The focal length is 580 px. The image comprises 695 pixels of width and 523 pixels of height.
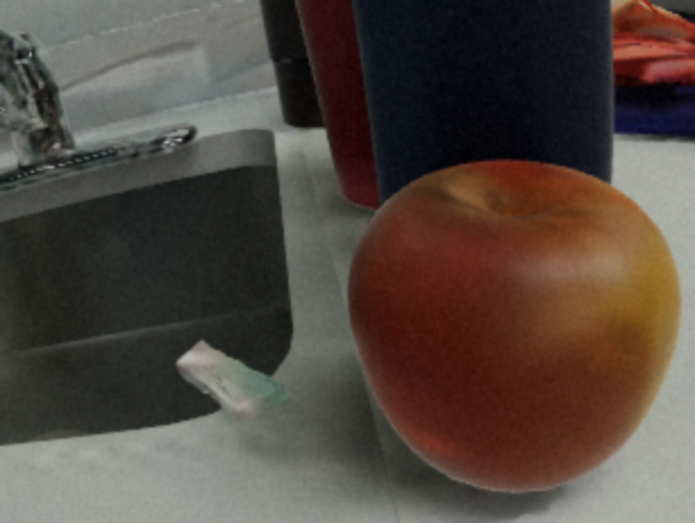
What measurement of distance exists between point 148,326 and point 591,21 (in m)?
0.45

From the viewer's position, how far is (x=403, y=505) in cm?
11.0

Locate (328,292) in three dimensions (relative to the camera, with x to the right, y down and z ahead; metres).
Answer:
(-0.006, 0.010, 0.192)

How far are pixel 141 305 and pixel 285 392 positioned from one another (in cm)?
38.3

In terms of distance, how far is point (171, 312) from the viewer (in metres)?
0.49

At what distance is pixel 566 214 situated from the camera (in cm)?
8.9

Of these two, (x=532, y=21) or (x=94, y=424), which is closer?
(x=532, y=21)

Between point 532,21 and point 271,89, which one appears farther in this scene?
point 271,89

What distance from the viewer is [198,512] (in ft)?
0.37

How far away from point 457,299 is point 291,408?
0.241 feet

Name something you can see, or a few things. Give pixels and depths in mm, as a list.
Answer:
- apple (491, 314): 80 mm
- red cloth (643, 57): 298 mm

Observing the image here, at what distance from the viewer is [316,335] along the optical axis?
0.558 ft

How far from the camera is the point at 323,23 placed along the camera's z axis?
0.692 ft

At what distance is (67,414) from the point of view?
0.41 meters

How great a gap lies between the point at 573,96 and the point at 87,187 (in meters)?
0.41

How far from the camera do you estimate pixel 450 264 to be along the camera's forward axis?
0.278 feet

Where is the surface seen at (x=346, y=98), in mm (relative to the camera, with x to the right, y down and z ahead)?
(0, -64, 224)
